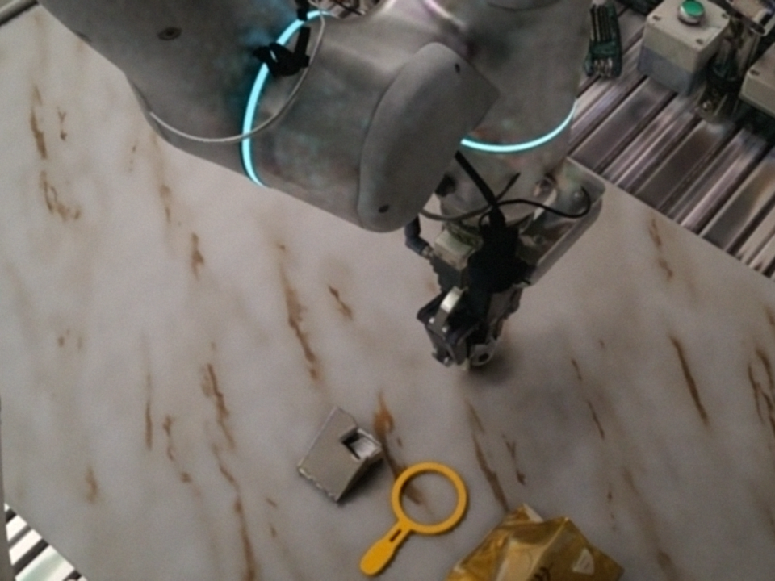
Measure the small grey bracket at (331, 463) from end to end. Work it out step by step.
Actual size ≈ 6.0 cm
Endpoints: (314, 484), (361, 429)
Size in pixels = √((361 - 314)² + (484 - 429)²) = 72 px
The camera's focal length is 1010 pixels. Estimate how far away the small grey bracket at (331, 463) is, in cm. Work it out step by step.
Depth = focal length × actual size / size in pixels = 1010 × 6.0 / 72 = 84.2 cm
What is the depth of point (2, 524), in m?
0.318
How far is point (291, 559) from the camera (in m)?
0.809
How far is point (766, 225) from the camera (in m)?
1.017
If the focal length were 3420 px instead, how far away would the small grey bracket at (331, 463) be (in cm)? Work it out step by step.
Depth = focal length × actual size / size in pixels = 3420 × 6.0 / 72 = 285.0 cm
